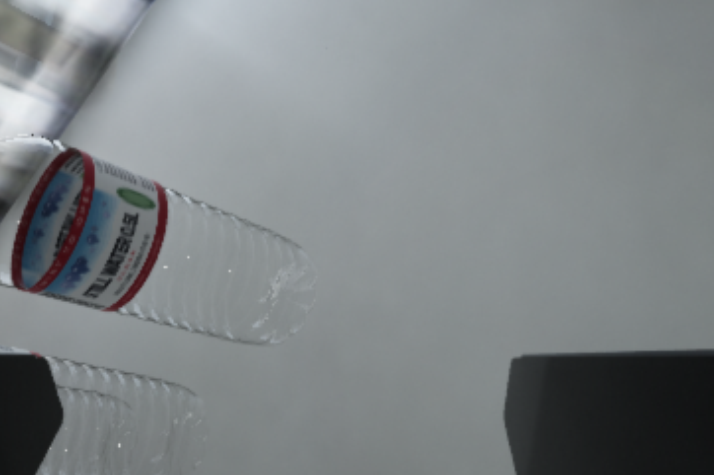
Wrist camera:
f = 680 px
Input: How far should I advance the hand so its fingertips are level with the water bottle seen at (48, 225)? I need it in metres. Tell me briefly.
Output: Estimated 0.153 m.
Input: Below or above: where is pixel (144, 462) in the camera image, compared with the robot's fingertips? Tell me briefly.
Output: In the camera image, pixel (144, 462) is below the robot's fingertips.
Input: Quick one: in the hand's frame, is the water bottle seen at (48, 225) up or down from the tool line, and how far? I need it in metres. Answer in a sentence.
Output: Move 0.066 m down.
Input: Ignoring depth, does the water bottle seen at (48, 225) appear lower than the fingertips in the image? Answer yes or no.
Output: No.
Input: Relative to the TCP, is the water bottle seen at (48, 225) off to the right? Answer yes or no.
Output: No
